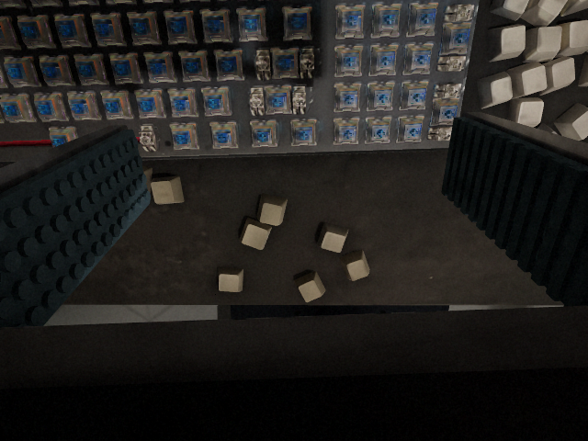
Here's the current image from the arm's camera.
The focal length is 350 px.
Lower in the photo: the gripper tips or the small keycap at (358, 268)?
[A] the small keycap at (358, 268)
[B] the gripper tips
A
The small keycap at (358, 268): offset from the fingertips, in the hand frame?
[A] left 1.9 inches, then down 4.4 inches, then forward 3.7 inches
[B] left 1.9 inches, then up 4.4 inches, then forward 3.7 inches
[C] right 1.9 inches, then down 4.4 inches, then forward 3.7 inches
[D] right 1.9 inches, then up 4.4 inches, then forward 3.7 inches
C
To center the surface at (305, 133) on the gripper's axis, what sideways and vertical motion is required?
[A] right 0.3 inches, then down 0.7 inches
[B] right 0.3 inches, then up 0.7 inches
A
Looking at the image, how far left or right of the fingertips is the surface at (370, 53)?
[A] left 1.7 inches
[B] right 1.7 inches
B
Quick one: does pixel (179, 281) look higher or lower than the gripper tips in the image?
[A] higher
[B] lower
B
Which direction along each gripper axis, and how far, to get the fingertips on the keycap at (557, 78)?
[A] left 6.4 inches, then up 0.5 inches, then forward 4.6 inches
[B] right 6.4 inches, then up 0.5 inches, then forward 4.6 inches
B
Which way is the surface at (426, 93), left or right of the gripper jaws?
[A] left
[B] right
B
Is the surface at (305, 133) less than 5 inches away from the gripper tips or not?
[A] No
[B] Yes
B
